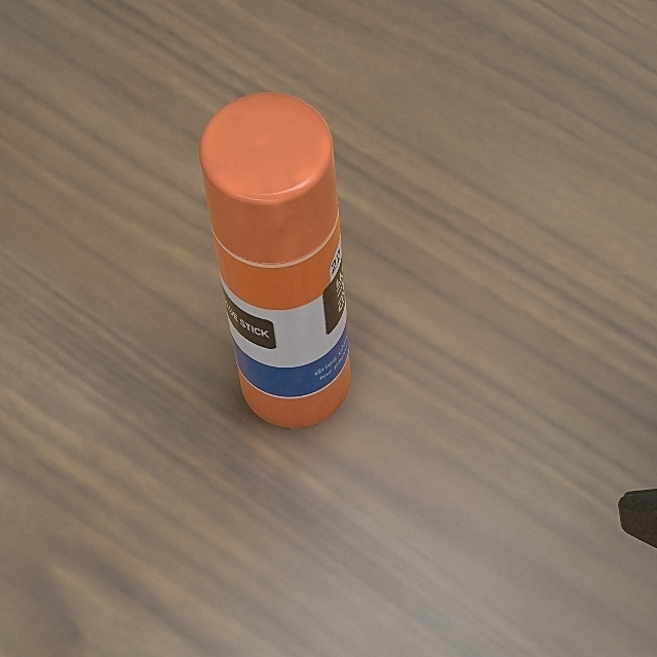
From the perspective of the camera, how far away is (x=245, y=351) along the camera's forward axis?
465mm

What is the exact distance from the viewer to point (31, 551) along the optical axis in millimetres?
480

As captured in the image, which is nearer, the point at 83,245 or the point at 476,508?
the point at 476,508

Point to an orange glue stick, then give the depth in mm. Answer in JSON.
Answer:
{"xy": [304, 375], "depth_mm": 468}

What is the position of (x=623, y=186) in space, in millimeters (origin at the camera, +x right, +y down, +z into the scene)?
(76, -37, 522)

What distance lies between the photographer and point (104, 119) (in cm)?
53.9

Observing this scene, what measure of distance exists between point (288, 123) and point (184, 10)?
0.511ft

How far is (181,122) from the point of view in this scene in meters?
0.537

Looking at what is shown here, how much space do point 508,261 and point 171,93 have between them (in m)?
0.103

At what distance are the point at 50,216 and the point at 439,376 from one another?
0.364 feet

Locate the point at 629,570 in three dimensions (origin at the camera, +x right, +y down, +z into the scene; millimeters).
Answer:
(70, 56, 472)

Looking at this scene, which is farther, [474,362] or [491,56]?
[491,56]

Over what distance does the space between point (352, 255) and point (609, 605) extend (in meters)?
0.112

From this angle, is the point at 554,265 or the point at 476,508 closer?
the point at 476,508

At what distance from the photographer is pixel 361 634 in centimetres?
46.7

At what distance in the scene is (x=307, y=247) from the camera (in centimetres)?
42.1

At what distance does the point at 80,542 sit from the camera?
1.578ft

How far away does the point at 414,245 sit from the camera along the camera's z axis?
516 millimetres
